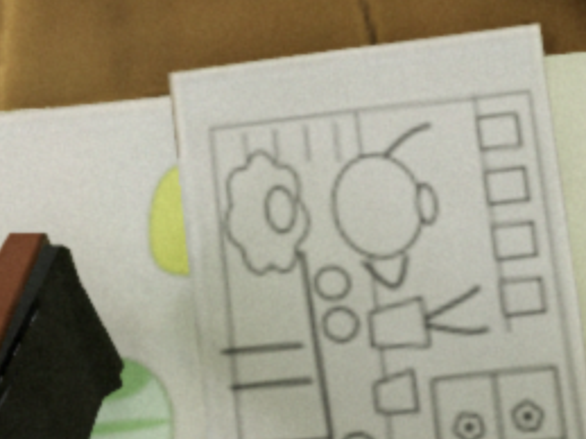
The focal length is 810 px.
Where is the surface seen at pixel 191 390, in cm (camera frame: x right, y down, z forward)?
(-1.5, 2.5, 12.7)

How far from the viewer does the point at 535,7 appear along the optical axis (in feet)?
0.40

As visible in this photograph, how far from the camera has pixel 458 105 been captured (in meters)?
0.12

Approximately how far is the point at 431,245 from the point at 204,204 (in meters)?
0.04

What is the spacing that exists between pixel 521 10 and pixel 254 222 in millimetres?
53

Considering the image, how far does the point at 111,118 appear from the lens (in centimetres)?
12.7

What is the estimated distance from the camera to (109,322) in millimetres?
128

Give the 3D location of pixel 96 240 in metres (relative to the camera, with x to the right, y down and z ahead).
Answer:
(-0.029, 0.003, 0.128)

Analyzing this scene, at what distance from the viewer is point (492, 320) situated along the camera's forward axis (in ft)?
0.40

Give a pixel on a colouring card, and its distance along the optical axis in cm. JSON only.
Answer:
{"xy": [320, 390], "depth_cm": 12.4}

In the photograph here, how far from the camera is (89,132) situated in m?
0.13

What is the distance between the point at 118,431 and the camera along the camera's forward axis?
128 mm

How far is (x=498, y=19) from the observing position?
123mm
